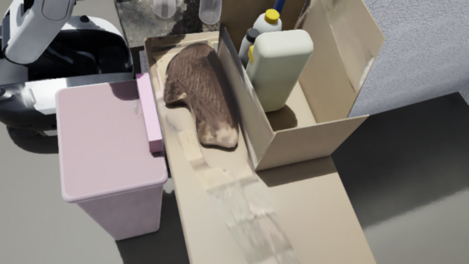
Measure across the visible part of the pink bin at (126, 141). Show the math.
Real size ≈ 29.7 cm
Edge pixels: (59, 167), (162, 151)
Apparent size = √((162 - 59)² + (167 - 151)²) = 104 px
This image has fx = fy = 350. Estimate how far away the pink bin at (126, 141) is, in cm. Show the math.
Depth = focal length · real size / apparent size = 350 · 29.7 / 104 = 100.0 cm
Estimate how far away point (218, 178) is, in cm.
98.6
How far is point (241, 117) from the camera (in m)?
1.041
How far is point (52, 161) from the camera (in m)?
1.866
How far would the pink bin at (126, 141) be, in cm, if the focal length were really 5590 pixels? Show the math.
Depth = focal length · real size / apparent size = 5590 · 29.7 / 104 = 1596.4 cm
